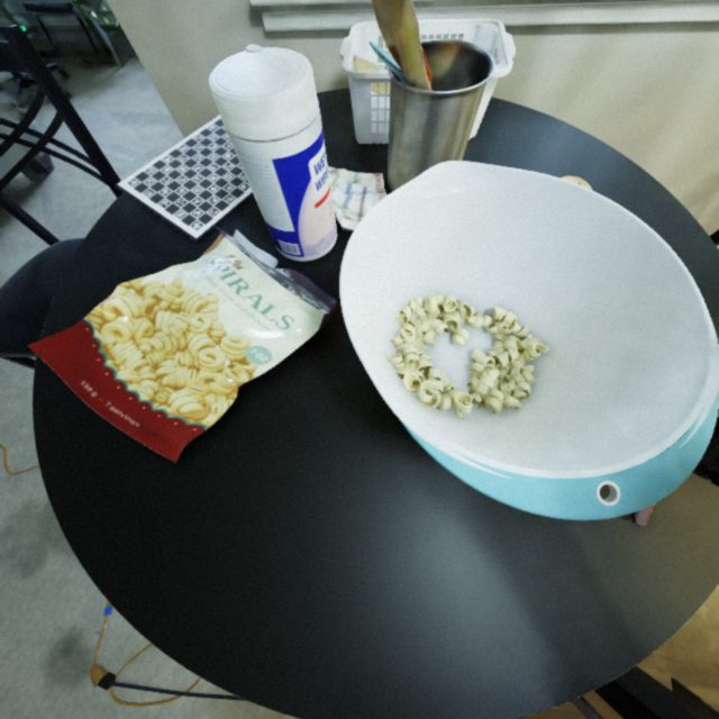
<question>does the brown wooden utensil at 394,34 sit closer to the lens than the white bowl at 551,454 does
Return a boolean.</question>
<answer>false</answer>
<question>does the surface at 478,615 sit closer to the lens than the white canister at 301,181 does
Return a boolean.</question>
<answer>true</answer>
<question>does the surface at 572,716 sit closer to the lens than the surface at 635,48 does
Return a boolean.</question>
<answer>false</answer>
